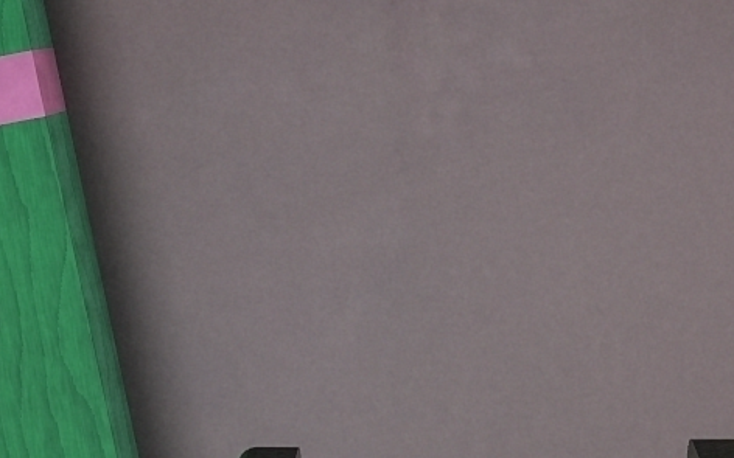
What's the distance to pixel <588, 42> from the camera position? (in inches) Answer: 15.7 in
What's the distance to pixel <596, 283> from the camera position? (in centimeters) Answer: 40.5 cm
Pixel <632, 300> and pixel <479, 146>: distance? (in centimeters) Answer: 4.8 cm
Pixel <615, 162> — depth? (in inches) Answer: 15.8 in
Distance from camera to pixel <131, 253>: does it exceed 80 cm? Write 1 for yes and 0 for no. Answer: 0
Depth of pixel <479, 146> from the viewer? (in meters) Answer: 0.403 m
